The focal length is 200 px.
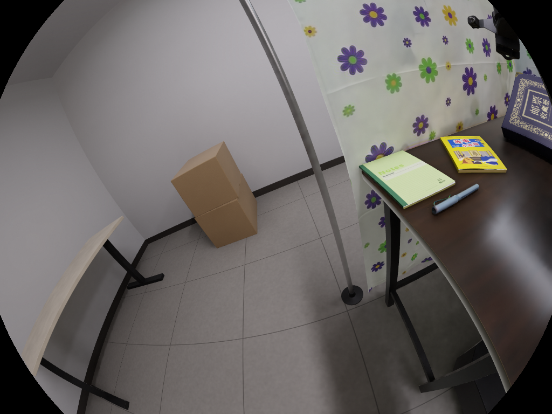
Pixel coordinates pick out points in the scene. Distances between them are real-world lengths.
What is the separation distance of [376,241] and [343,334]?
0.499m

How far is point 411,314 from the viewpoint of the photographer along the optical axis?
2.382 ft

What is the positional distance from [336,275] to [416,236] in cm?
90.1

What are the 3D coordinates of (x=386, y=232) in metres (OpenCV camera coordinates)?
(0.349, 0.081, 0.576)

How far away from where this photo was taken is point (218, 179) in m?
1.482

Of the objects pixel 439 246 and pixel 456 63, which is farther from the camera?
pixel 456 63

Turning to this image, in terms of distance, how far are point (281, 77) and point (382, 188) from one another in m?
0.358

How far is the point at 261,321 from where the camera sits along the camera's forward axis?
104.6 cm

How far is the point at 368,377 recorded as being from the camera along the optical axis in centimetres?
58.8

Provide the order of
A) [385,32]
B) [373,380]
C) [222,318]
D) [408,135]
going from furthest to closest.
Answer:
[222,318] > [373,380] > [408,135] > [385,32]

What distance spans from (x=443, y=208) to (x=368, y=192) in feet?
0.958

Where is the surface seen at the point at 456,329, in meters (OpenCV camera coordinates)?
(0.814, 0.550, 0.539)

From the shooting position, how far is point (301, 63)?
1611mm

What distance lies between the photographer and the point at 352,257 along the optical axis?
1.165 metres

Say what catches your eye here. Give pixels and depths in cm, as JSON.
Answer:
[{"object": "yellow paperback book", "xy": [484, 160], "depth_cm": 29.9}, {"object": "curtain", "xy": [325, 94], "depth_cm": 40.7}, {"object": "pale green notebook", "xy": [409, 178], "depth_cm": 39.0}]

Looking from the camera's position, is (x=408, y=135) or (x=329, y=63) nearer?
(x=329, y=63)

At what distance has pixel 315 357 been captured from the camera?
768 mm

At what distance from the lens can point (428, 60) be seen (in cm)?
32.9
